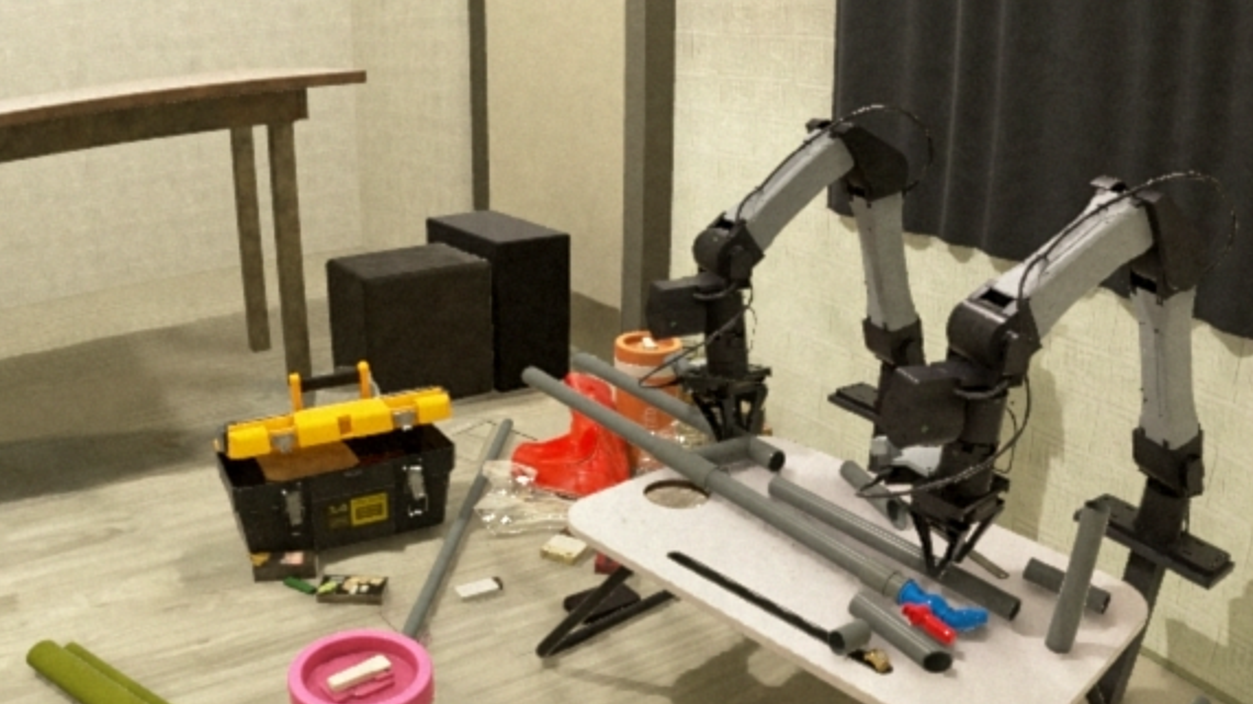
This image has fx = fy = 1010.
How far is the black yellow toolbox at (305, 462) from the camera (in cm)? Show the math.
Real size ≈ 38.0 cm
Edge pixels: (222, 478), (447, 437)
Size in the image = √((447 − 222)² + (478 − 437)²) = 229 px
Depth = focal length × real size ÷ size in the image = 1010 × 38.0 ÷ 229 = 167.6 cm
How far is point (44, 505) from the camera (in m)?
1.752
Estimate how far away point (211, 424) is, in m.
2.089
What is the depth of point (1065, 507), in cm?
135.1
